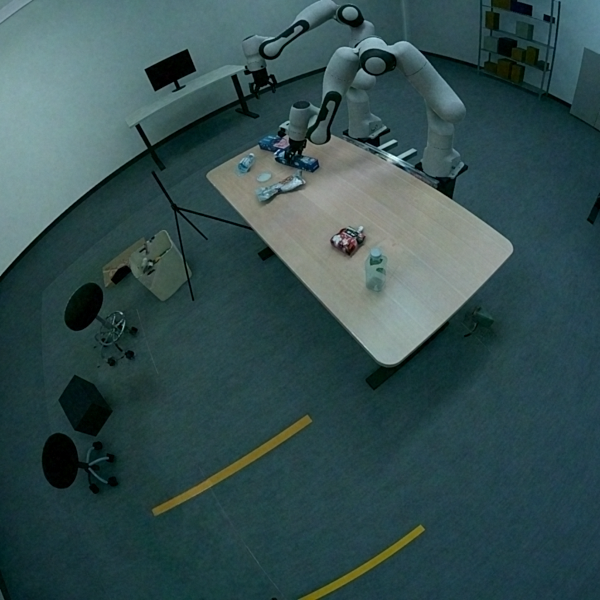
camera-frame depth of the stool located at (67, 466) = 1.0 metres
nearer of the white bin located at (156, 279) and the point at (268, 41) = the point at (268, 41)
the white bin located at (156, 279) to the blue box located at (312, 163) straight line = 1.3 metres
